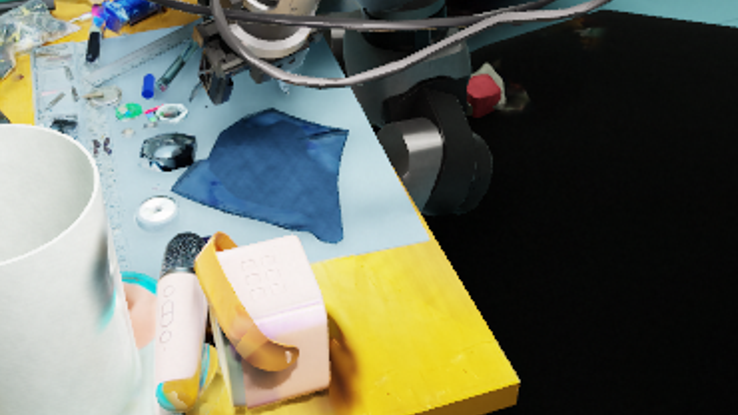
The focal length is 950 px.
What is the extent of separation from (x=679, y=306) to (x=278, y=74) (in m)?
0.74

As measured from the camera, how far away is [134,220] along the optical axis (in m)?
0.76

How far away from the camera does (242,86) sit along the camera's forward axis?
0.91 meters

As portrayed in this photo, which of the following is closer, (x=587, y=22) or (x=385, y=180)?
(x=385, y=180)

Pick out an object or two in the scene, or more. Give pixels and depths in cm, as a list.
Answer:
- black watch case (172, 156): 81.8 cm
- pink speaker box (270, 338): 57.5 cm
- dark navy cloth (264, 156): 81.6 cm
- pink microphone (186, 294): 63.1 cm

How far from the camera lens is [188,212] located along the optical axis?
769 mm

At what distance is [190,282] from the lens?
0.64m

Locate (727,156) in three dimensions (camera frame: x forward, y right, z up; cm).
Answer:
(129.9, 48.6, 6.9)

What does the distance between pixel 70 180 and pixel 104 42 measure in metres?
0.43

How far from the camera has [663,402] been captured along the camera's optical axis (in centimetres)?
99.7

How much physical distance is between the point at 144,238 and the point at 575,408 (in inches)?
19.58

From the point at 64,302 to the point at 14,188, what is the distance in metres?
0.11

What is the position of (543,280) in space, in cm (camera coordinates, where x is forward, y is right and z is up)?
(112.9, 20.6, -8.6)

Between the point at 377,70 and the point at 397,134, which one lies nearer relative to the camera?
the point at 377,70

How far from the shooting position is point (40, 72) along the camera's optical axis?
927 mm

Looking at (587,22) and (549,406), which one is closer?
(549,406)

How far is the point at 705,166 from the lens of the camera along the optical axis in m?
1.28

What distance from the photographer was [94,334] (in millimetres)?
550
